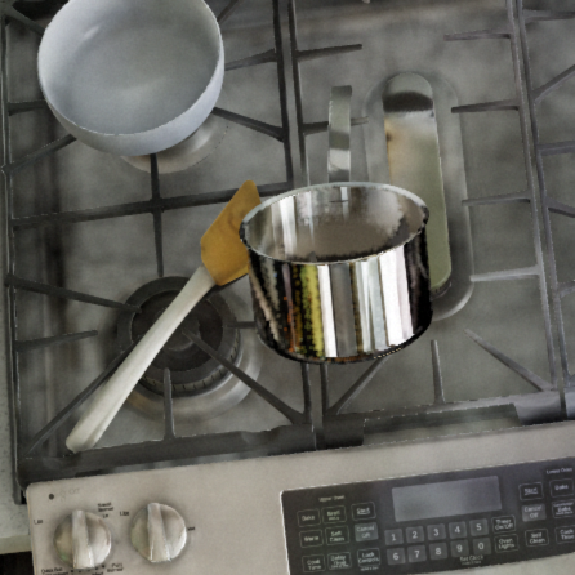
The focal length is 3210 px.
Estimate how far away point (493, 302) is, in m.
2.987
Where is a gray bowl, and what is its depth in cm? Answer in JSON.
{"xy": [142, 67], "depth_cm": 306.9}
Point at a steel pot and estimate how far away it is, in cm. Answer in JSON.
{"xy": [320, 299], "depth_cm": 280.8}
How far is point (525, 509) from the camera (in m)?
2.853
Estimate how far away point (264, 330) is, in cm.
286.8
